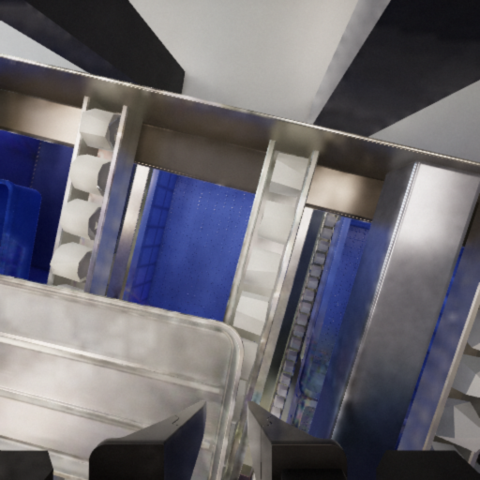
The gripper is lined up with the point at (170, 360) once it moves 4.6 centimetres left and 1.6 centimetres up.
Seen from the wrist camera, the point at (84, 153) is offset from the fingertips by 12.3 centimetres left.
To bring the fingertips to the point at (230, 121), the gripper must move 0.2 centimetres right, 19.2 centimetres up and 0.7 centimetres forward.
Aligning the fingers with the point at (84, 153), as seen in the wrist camera, takes a vertical move of 18.3 centimetres up.
